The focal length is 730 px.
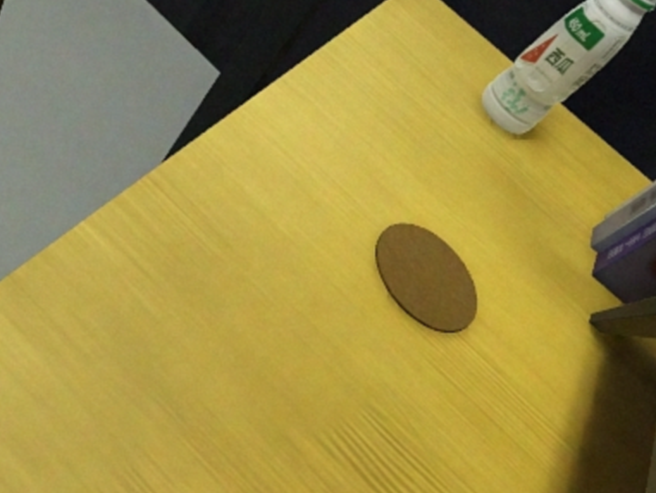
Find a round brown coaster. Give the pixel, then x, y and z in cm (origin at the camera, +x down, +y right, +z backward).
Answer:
[451, 307], at (4.6, 9.5, -61.7)

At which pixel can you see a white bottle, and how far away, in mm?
(553, 69), 767 mm

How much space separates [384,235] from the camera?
2.030 ft

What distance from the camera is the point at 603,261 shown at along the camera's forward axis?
76.4 cm

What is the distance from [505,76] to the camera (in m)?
0.809

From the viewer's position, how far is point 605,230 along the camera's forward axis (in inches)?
31.00

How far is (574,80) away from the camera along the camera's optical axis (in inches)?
30.37
